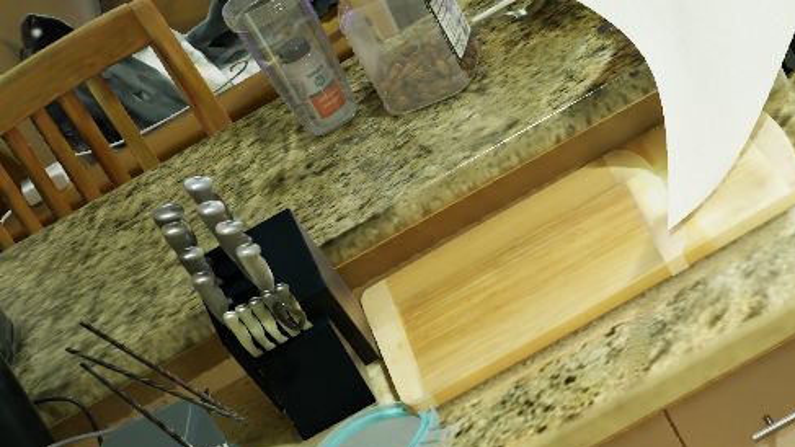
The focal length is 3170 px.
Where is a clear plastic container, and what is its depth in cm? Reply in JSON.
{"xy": [315, 66], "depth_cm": 372.5}
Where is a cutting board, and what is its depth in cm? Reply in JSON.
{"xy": [586, 238], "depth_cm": 341.1}
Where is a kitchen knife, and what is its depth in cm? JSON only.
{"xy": [250, 250], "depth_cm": 321.6}
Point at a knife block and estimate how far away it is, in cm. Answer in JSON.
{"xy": [307, 374], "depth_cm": 334.5}
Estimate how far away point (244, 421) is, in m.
3.21
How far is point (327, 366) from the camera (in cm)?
334.5
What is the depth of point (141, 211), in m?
3.86
